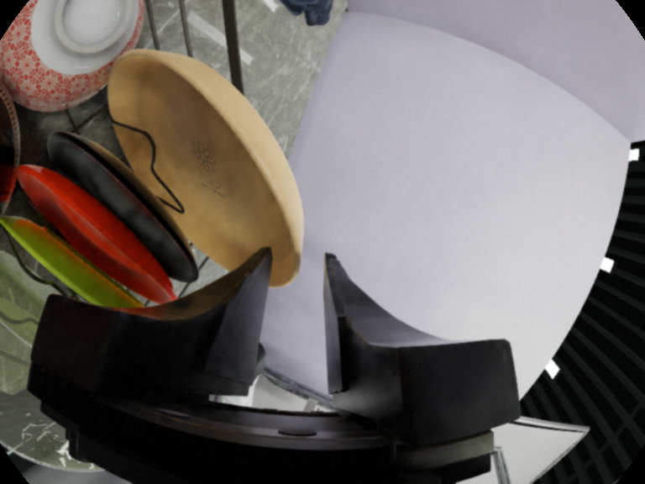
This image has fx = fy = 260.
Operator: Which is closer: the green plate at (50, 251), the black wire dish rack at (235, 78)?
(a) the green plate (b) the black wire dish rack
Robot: (a) the green plate
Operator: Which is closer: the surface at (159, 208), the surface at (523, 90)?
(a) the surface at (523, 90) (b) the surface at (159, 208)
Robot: (b) the surface at (159, 208)
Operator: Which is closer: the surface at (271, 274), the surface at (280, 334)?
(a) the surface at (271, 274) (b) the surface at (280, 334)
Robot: (a) the surface at (271, 274)
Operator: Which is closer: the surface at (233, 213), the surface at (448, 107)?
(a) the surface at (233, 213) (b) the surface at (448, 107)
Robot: (a) the surface at (233, 213)
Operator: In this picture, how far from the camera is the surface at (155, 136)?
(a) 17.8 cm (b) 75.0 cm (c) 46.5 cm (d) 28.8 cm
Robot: (a) 17.8 cm
